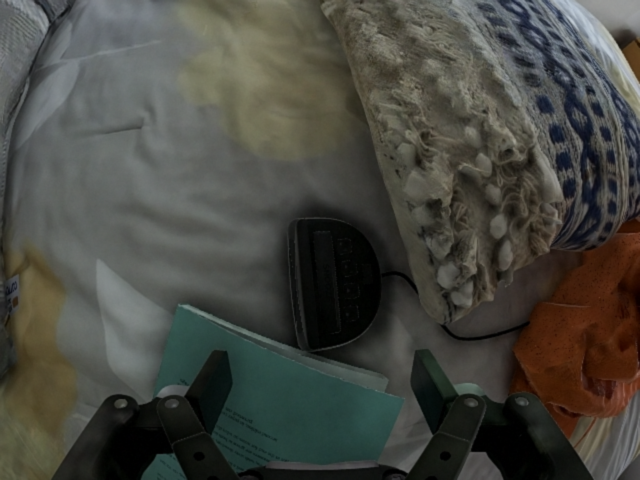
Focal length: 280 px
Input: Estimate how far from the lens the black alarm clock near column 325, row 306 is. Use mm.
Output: 182 millimeters
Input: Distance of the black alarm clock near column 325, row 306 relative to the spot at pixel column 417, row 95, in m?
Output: 0.147 meters
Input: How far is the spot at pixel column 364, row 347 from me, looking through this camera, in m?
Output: 0.213 meters
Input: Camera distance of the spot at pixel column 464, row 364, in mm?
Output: 211 millimeters
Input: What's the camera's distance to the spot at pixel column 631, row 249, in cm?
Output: 13.8 centimeters
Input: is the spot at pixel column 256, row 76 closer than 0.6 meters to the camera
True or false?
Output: true
